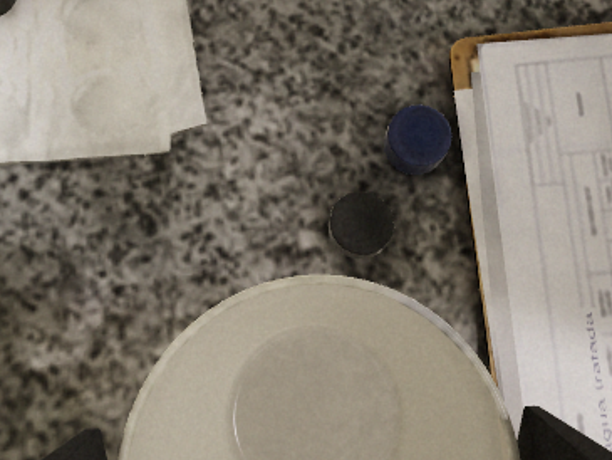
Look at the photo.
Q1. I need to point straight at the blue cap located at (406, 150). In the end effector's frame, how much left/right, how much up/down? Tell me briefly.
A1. Shift 0.037 m right and 0.034 m up.

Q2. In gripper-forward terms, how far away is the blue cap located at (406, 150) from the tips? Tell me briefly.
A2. Still 0.111 m.

